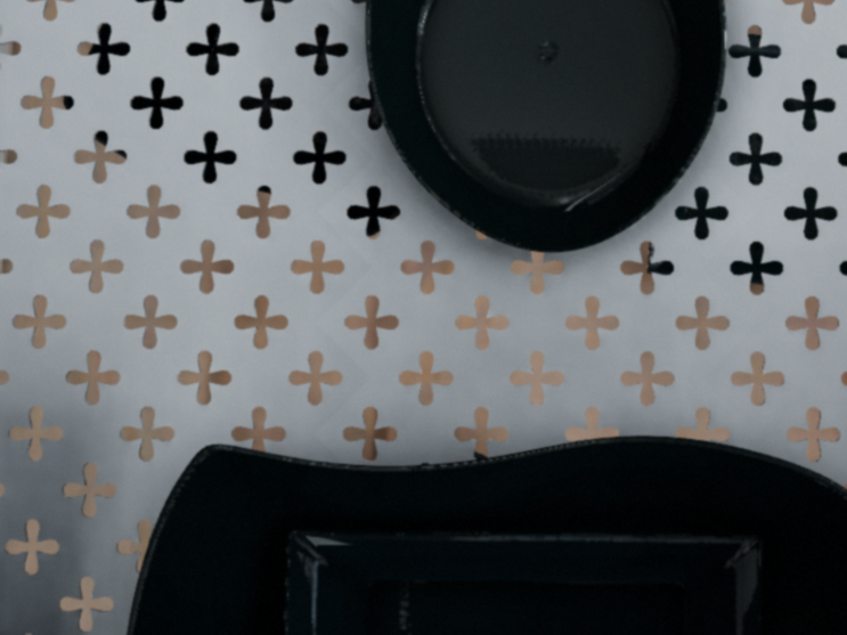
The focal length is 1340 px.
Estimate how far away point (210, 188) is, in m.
0.194
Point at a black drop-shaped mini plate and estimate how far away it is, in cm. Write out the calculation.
Location: (488, 74)
Edge pixels: (366, 6), (724, 6)
Apparent size = 724 − 366 = 358 px
True size ≈ 5.0 cm
Distance from the camera = focal length × true size / apparent size = 1340 × 5.0 / 358 = 18.7 cm
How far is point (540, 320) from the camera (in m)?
0.193
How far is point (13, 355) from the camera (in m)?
0.192
